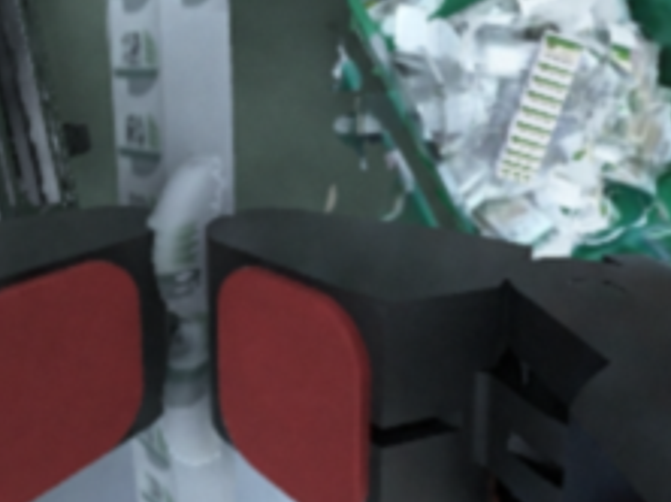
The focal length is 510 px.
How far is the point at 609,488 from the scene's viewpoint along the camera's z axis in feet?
0.157

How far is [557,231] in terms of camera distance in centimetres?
76.9

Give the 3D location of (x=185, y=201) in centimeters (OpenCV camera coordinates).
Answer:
(-3.0, -1.1, 9.4)

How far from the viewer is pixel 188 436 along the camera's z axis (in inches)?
4.27

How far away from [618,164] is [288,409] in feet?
2.545

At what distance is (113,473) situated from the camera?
18.38 inches

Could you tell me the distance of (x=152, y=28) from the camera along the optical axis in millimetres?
100

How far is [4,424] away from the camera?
7.6cm

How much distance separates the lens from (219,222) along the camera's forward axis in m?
0.098

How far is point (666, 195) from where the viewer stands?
0.785m

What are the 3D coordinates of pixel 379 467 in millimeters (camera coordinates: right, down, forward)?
(4, 27, 79)

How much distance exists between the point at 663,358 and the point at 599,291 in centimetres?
1.6

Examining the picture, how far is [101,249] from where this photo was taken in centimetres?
8.4

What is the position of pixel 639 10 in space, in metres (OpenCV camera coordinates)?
(0.422, -0.354, 0.722)
